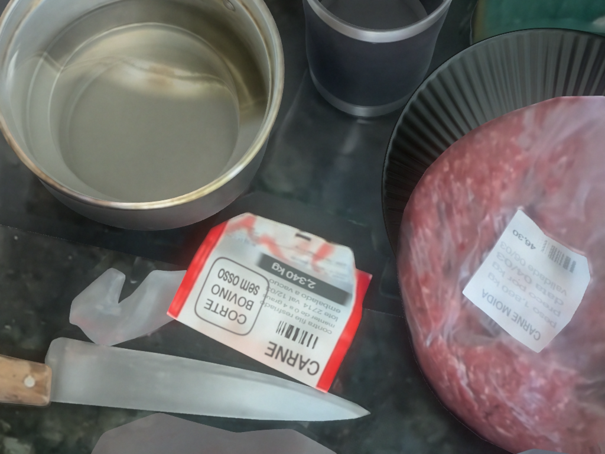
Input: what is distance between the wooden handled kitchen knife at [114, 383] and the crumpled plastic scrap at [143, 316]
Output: Best guess: 4.7 centimetres.
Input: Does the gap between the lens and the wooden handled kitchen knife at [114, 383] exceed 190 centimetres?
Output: No.
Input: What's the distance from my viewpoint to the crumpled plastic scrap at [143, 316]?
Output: 105.8 centimetres from the camera.
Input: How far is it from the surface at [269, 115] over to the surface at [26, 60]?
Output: Just about 17.6 centimetres.
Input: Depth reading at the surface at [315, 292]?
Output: Roughly 106.5 centimetres.
